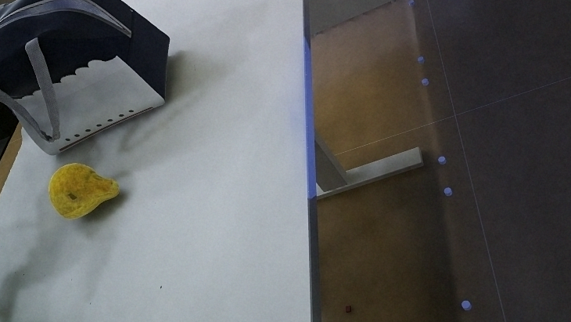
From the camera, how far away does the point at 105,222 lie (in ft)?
2.39

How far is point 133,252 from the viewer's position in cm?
66.2

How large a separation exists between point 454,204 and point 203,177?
88.4 cm

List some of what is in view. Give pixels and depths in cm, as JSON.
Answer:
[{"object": "dark blue lunch bag", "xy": [96, 44], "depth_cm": 74.4}, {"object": "yellow fruit", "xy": [77, 200], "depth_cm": 71.6}]

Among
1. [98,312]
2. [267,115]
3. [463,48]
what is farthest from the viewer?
[463,48]

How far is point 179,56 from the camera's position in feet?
2.96

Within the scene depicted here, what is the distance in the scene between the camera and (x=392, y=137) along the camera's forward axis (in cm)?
162.9

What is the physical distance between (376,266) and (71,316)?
0.89m

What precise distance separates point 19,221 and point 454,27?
56.08 inches

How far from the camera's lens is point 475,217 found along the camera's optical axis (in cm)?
134.2

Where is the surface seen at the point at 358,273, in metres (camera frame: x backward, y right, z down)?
(-1.409, 0.184, 0.282)

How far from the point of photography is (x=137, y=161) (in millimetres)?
779

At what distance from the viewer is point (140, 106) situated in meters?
0.83

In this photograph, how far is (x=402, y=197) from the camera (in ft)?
4.87

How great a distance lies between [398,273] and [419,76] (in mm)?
664

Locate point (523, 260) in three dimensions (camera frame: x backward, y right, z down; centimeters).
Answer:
(-122.2, 51.9, 21.7)

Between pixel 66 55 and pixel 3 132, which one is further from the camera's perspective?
pixel 3 132

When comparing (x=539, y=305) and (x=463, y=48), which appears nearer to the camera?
(x=539, y=305)
